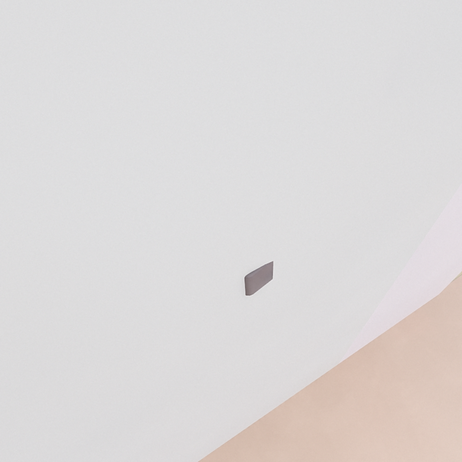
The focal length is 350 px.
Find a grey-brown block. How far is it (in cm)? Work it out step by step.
Location: (253, 284)
Edge pixels: (244, 288), (273, 267)
Size in the image = sqrt((273 - 244)**2 + (288 - 267)**2) = 36 px
Real size ~ 3.0 cm
Depth = focal length * real size / size in the image = 350 * 3.0 / 36 = 29.2 cm
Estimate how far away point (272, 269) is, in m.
0.30
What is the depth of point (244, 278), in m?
0.28
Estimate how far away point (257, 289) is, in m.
0.31
